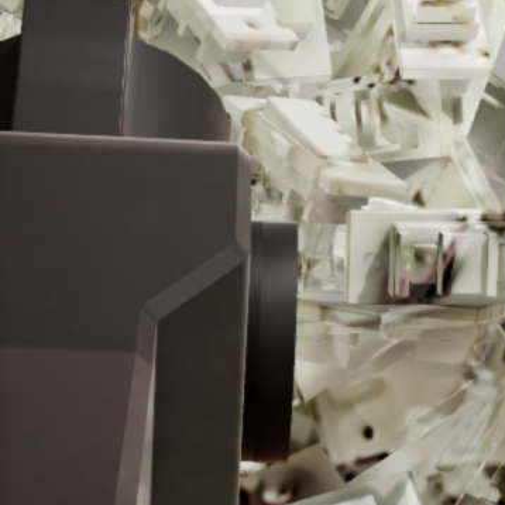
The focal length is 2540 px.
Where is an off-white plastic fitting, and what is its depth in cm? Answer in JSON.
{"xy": [459, 257], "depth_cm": 61.2}
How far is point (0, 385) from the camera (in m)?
0.28
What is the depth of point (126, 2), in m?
0.45
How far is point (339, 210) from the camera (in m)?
0.63
